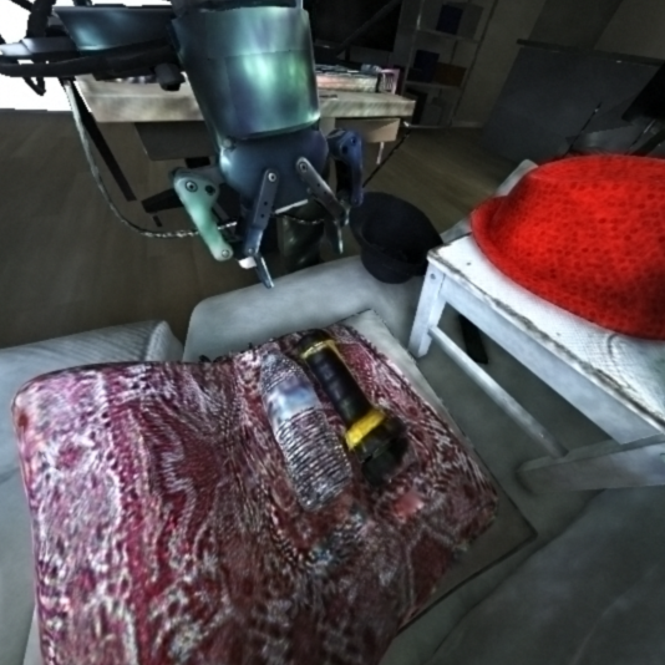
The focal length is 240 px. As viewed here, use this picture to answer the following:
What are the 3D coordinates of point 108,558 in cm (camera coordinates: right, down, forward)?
(-15.2, 15.1, 19.6)

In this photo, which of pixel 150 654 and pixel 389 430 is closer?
pixel 150 654

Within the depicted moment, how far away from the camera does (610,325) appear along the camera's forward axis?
20.7 cm

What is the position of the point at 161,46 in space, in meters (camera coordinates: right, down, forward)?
(-0.083, -0.142, 0.106)

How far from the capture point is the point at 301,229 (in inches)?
22.60

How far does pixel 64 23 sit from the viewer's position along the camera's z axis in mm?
121

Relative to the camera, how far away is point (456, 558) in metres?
0.27

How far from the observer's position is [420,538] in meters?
0.27

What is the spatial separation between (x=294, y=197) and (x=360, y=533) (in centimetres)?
32.5

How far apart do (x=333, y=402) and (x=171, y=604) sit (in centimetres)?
20.0

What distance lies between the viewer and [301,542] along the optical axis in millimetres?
264

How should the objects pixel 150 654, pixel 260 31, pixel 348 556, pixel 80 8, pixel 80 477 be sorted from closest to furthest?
pixel 260 31 → pixel 80 8 → pixel 150 654 → pixel 80 477 → pixel 348 556

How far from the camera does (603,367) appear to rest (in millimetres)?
195

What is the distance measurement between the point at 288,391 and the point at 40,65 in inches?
11.06

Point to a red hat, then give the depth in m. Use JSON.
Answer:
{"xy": [645, 228], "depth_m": 0.177}

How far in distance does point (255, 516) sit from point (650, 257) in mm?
438

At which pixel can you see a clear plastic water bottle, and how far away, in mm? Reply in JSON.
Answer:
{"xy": [304, 425], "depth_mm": 275}

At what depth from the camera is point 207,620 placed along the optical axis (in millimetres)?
201

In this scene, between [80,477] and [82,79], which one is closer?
[80,477]
